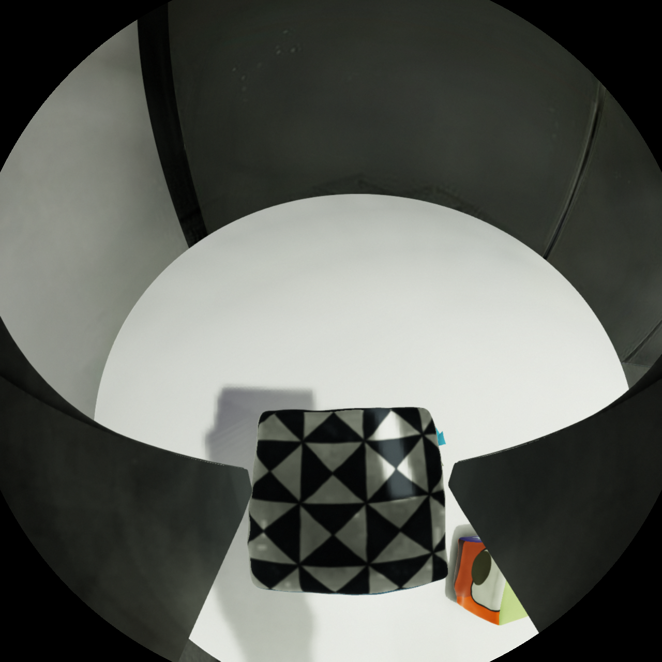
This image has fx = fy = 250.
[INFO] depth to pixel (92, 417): 48.6 cm
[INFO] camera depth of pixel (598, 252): 60.8 cm
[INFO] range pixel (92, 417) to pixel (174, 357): 57.6 cm
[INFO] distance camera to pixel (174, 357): 30.6 cm
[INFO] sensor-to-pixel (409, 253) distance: 45.5 cm
